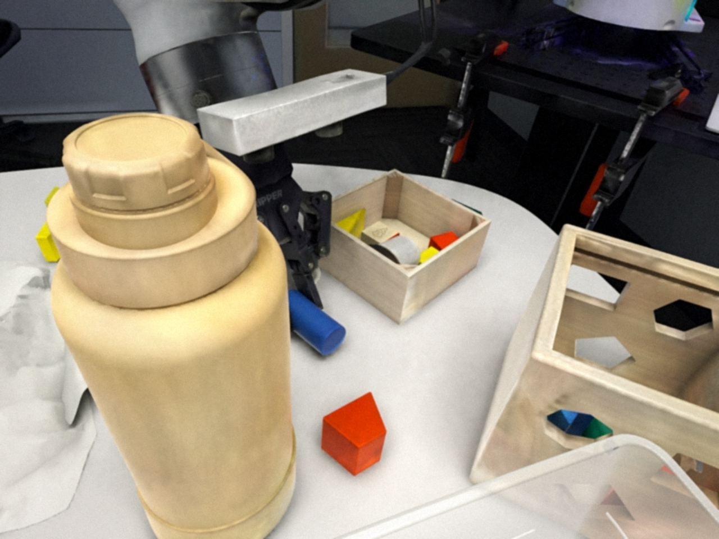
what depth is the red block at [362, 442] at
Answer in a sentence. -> In camera coordinates, the red block at [362, 442] has a depth of 31 cm.
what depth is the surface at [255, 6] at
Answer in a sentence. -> In camera coordinates, the surface at [255, 6] has a depth of 29 cm.
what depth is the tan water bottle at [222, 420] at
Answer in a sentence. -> In camera coordinates, the tan water bottle at [222, 420] has a depth of 19 cm.
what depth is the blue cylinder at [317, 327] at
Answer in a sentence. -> In camera coordinates, the blue cylinder at [317, 327] has a depth of 39 cm.
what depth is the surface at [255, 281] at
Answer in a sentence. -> In camera coordinates, the surface at [255, 281] has a depth of 17 cm.
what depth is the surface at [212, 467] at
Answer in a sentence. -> In camera coordinates, the surface at [212, 467] has a depth of 21 cm.
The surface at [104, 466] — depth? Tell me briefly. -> The scene depth at the surface at [104, 466] is 32 cm.
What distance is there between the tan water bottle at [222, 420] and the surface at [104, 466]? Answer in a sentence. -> Taking depth into account, the tan water bottle at [222, 420] and the surface at [104, 466] are 19 cm apart.
